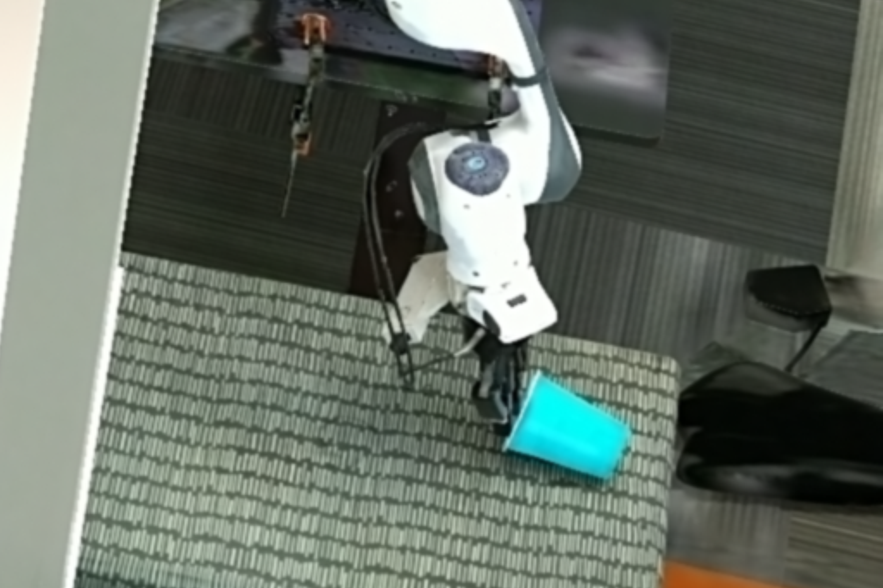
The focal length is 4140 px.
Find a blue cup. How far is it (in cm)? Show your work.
Position in the image: (540, 428)
Edge pixels: (521, 410), (619, 455)
Span in the image = √((619 - 521)² + (455 - 410)²) = 108 px
True span ≈ 11.7 cm
Depth = focal length × true span / span in the image = 4140 × 11.7 / 108 = 448.5 cm
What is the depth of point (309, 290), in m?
4.635
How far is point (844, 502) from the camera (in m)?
5.312
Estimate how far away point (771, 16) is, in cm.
605.2
